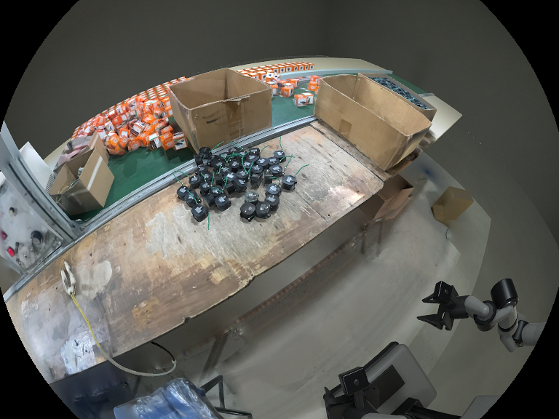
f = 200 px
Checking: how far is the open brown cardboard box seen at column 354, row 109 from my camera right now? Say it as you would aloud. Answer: Fifty-five centimetres.
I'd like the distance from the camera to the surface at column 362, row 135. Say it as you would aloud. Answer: Fifty-eight centimetres.
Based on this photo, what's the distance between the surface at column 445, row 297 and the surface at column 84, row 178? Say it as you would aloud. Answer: Ninety-eight centimetres.
